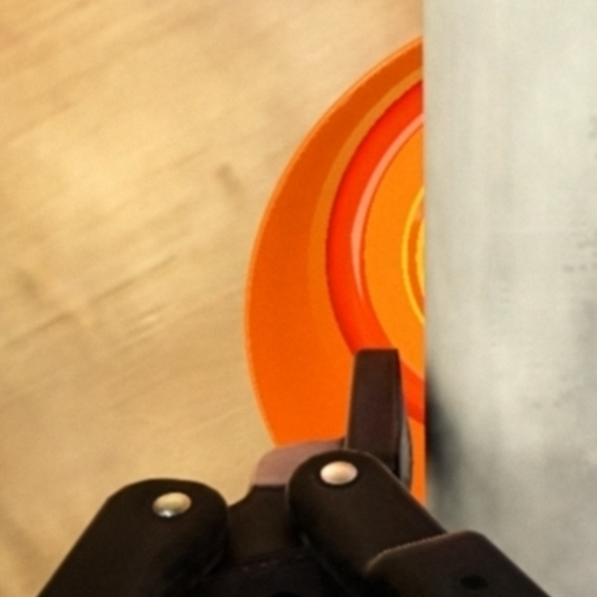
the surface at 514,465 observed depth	13 centimeters
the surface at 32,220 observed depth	23 centimeters
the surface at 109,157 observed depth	23 centimeters
